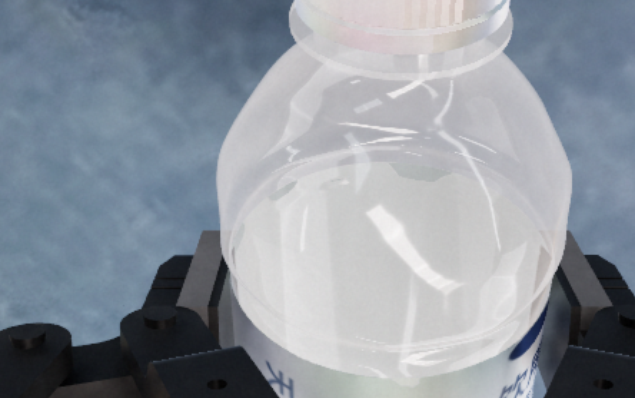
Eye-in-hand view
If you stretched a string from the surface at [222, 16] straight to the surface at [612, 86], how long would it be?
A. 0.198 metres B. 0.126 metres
B
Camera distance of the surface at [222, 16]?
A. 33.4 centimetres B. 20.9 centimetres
A
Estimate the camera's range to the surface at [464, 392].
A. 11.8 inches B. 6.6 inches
B
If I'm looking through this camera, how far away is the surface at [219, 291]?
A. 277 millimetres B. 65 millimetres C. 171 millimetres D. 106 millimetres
C
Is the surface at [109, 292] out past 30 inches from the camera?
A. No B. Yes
A
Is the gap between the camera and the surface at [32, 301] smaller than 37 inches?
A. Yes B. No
A
